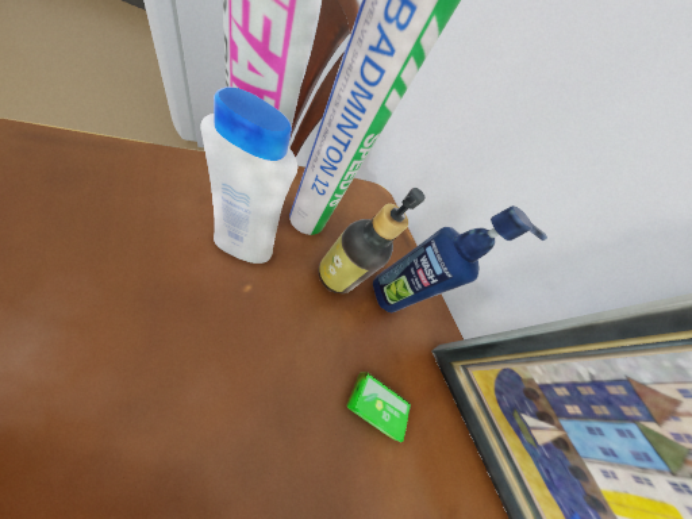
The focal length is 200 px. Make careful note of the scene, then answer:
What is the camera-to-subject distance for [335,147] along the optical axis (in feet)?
0.771

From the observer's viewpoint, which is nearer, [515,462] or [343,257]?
[343,257]

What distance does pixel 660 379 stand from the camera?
20.5cm

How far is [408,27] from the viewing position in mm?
151

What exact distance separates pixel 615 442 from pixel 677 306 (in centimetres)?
16.9

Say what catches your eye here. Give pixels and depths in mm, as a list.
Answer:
- dark blue bottle (410, 283): 304 mm
- white lotion bottle (243, 123): 145 mm
- green rectangular pack (389, 408): 278 mm
- dark grey pump bottle (358, 256): 252 mm

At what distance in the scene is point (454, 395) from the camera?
345 millimetres

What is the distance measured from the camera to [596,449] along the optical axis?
23.9 cm

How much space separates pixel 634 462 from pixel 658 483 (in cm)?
1.8

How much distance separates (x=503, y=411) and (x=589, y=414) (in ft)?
0.314

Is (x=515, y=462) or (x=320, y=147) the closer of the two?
(x=320, y=147)

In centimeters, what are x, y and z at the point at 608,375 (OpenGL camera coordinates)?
(29.9, -13.1, -23.0)

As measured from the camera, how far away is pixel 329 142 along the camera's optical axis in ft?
0.770

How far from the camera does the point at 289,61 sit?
17.5 cm

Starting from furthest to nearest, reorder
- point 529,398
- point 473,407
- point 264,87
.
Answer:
point 473,407 > point 529,398 > point 264,87

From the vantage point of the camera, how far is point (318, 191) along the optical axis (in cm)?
29.0

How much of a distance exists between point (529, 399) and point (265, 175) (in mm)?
438

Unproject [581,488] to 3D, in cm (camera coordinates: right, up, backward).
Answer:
(29.1, -28.3, -25.0)
